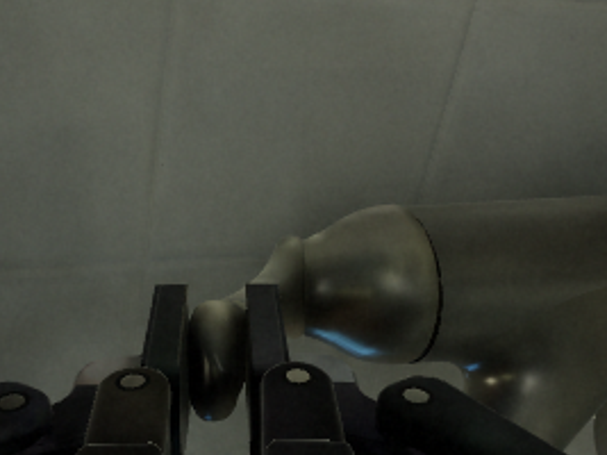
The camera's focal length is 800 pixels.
Prompt: Is the camera more than 45 cm away from the faucet near (585, 331)?
Response: no

Prompt: Give me the depth of point (444, 358). Roughly is fine.
Response: approx. 26 cm

Prompt: 40 cm: is point (321, 32) farther than that from the camera?
Response: no

Prompt: What's the depth of point (303, 183) in this frame? Roughly is fine.
Response: approx. 30 cm

Prompt: How far off is point (135, 64) from whoever took this picture? Roughly is fine.
Response: approx. 25 cm

Prompt: I'm trying to figure out if point (144, 226) or point (537, 174) is closer to the camera. Which?
Response: point (144, 226)

